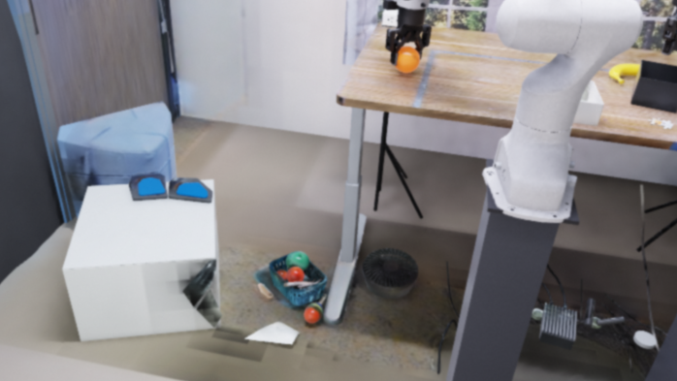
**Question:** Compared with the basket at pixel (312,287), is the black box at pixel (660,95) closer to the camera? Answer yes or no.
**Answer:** Yes.

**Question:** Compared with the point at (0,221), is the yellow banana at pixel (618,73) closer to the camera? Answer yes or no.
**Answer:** Yes.

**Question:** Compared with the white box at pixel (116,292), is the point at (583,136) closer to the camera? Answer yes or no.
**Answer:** Yes.

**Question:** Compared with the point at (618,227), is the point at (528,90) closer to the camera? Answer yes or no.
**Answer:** Yes.

